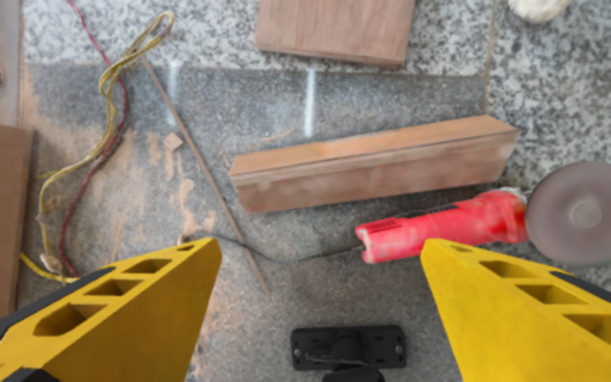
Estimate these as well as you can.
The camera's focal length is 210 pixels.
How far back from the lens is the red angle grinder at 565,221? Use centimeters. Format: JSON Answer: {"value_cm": 25.1}
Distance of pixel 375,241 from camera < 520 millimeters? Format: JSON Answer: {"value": true}
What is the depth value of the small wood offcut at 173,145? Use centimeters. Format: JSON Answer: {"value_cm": 38.8}
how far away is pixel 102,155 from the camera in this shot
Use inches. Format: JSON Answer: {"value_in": 15.5}
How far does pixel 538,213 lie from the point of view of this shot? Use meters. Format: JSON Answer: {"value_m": 0.255}
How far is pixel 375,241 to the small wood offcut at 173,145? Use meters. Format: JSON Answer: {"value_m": 0.394}
